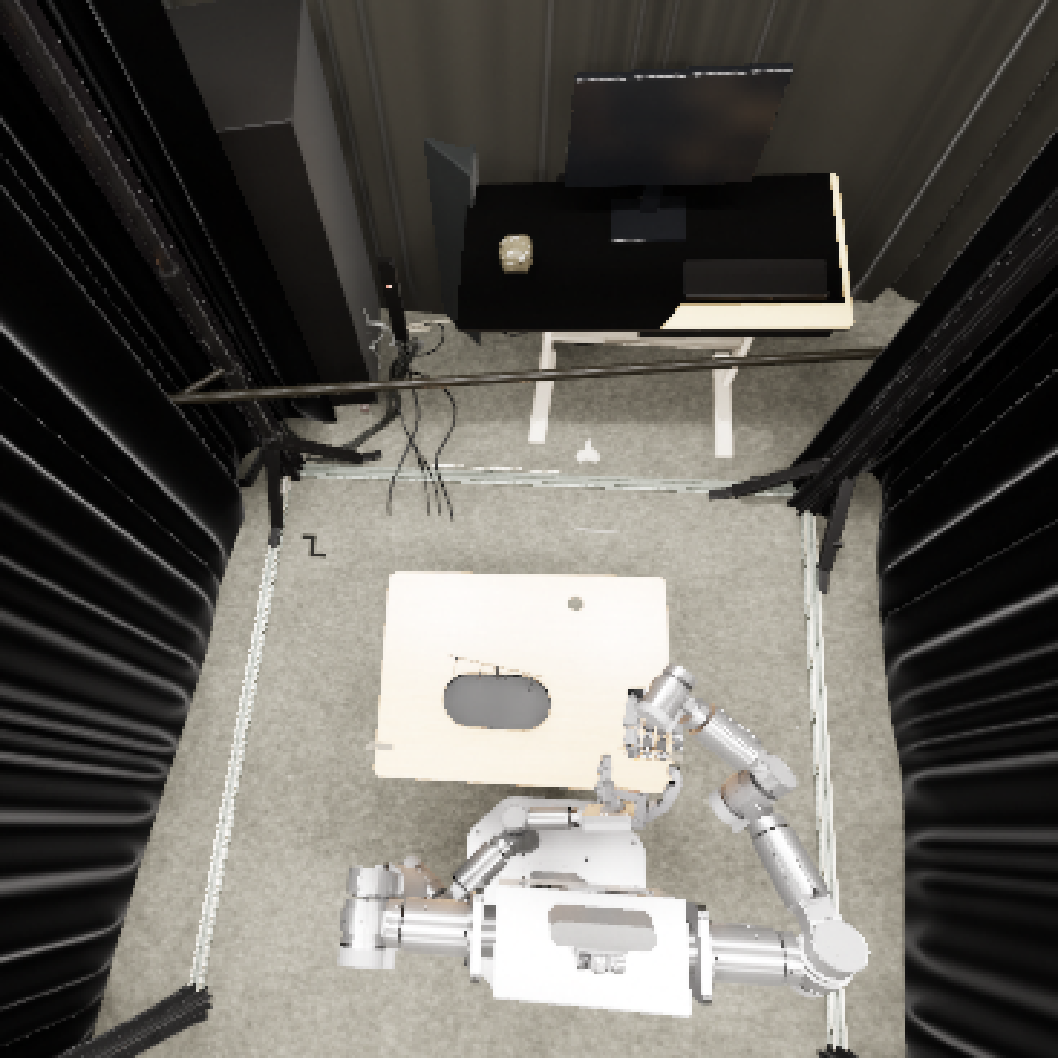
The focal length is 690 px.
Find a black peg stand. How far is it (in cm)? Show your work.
Position in the image: (503, 699)
Opposite edges: (444, 693), (550, 701)
Apparent size = sqrt((550 - 444)^2 + (701 - 693)^2) = 106 px
Real size: about 29.4 cm
Depth = focal length * real size / apparent size = 690 * 29.4 / 106 = 191.4 cm
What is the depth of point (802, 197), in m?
2.227
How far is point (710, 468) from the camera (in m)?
2.766
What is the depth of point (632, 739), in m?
1.458
